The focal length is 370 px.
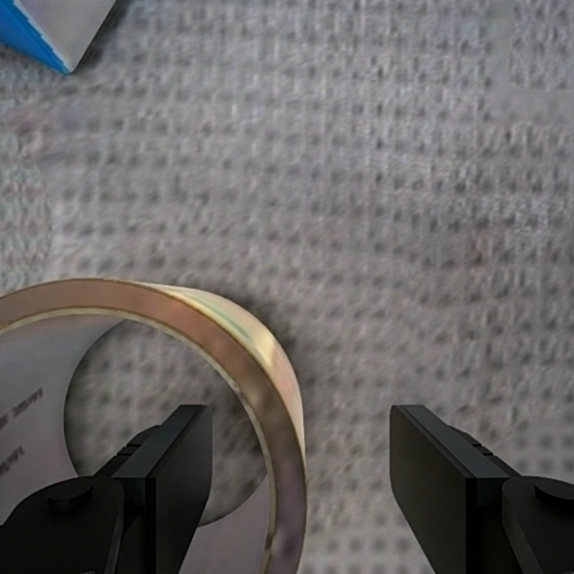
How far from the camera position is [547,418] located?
0.404 ft

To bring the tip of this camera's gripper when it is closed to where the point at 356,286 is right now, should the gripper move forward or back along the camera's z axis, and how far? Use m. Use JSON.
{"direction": "forward", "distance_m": 0.038}

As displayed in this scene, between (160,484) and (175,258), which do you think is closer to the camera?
(160,484)

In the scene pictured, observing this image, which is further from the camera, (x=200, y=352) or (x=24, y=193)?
(x=24, y=193)

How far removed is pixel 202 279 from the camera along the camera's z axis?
124 millimetres

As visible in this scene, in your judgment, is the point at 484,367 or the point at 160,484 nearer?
the point at 160,484

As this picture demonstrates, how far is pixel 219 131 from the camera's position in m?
0.124

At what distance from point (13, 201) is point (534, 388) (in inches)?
7.28

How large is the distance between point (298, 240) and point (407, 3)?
8.7 cm

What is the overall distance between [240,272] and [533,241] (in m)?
0.098

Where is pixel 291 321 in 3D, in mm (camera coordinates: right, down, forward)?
(1, 12, 123)

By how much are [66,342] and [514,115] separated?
6.20 inches

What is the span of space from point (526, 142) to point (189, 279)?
4.76 inches

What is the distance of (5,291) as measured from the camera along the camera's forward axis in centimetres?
12.4

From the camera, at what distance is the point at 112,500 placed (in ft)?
0.151

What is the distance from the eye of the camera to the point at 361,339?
0.123m

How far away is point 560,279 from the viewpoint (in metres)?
0.123

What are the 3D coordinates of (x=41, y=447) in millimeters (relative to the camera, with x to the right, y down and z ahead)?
(-74, 49, 112)

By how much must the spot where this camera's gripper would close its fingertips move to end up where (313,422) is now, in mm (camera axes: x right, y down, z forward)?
(5, 7, 38)

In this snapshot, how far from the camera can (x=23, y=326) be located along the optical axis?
7.5cm

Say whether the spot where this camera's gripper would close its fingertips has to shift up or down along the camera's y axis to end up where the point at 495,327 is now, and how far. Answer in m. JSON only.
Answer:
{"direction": "up", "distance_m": 0.025}

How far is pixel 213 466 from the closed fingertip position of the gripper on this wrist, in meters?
0.052

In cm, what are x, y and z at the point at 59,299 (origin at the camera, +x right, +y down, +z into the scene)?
(-4.5, 0.2, 7.3)

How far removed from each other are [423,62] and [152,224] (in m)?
0.105

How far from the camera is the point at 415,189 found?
0.405 feet
